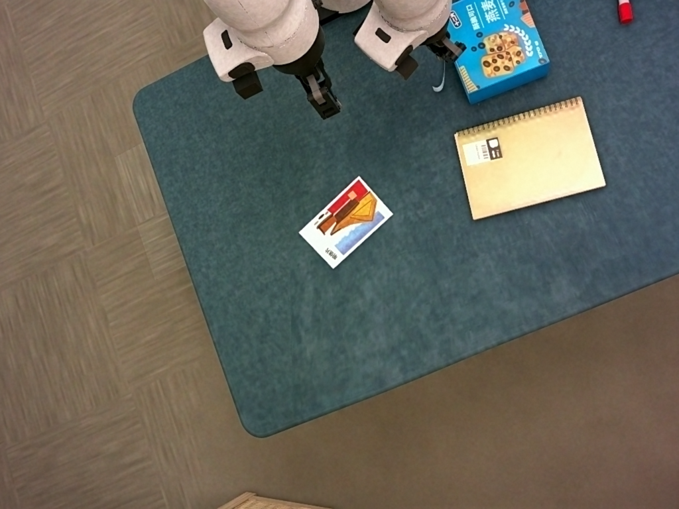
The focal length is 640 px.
### Which object has the greater depth, the surface at (188,371) or the tan spiral notebook at (512,164)? Tell me briefly.
The surface at (188,371).

### Taking 47 cm as the threshold, is the white picture card at (351,214) beyond it from the camera?
yep

### The surface at (91,2) vs the surface at (230,25): is the first one nearer the camera?
nope

### Estimate depth: the surface at (18,107). Answer in a sentence.
It's roughly 229 cm from the lens.

### In this photo, does the surface at (515,169) lie less than 80 cm from the point the shot was taken from?
nope

### How far off is the surface at (223,419) from whoever took this picture? Answer in a sentence.
That's 194 cm.

### Checking: how far is the surface at (69,36) from my camera right now? Answer in a sentence.
I'd estimate 227 cm.

### Distance between the tan spiral notebook at (512,164) and the white picture card at (351,214) please
Tell me briefly.
Looks like 29 cm.

